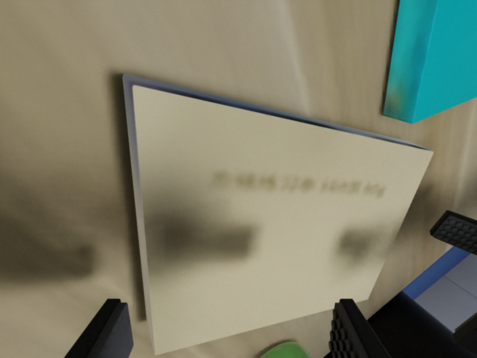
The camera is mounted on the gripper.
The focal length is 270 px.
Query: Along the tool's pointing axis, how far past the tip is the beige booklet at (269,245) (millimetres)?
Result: 34 millimetres
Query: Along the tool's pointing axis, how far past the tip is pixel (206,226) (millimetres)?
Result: 15 millimetres
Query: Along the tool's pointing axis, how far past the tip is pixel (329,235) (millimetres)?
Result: 55 millimetres
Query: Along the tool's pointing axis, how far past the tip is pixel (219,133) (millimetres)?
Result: 10 millimetres
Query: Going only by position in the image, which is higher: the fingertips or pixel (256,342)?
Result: The fingertips
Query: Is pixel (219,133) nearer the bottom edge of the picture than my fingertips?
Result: No
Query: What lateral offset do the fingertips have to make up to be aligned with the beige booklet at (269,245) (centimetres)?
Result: Right 1.9 centimetres
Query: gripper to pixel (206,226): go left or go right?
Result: Left
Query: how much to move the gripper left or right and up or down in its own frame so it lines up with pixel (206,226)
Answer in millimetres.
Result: Left 11 millimetres and up 25 millimetres
